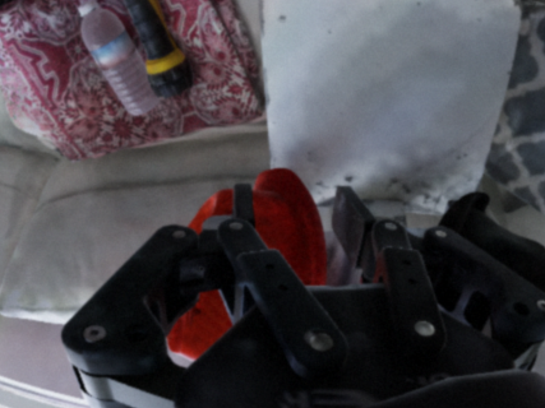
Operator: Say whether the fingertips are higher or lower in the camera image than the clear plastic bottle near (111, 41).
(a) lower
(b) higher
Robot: (a)
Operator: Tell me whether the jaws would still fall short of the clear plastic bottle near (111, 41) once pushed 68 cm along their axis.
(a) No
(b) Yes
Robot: (a)
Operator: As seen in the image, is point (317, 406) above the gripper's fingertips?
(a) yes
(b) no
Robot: (b)
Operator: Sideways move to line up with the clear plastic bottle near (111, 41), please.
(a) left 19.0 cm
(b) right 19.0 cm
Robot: (a)
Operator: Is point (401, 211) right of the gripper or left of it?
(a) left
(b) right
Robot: (b)
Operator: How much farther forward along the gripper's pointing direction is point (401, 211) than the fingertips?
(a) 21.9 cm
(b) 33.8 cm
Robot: (a)
